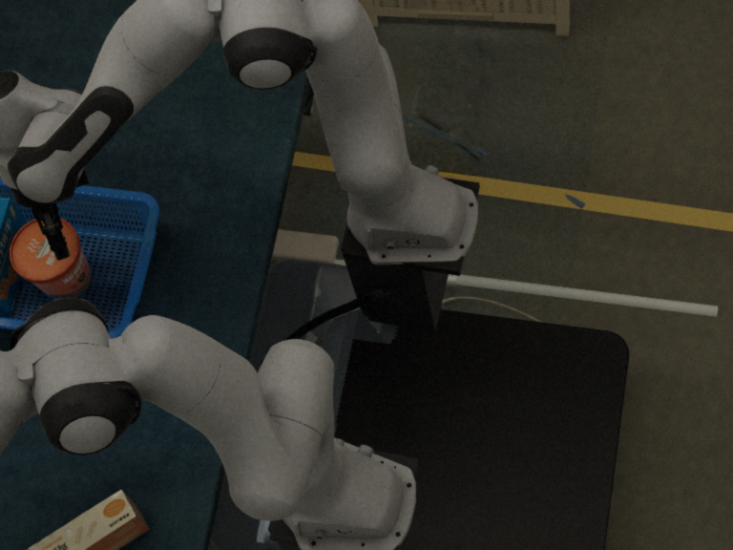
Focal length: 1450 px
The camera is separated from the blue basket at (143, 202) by 8.1 feet.
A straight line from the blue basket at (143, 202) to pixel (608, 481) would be 3.5 feet long.
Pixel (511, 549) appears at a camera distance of 9.2 feet.
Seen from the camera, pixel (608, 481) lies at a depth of 9.3 feet.
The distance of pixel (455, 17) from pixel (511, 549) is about 4.4 feet.
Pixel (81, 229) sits 8.4 feet from the camera.
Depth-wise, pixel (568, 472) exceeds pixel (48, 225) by 2.0 feet.
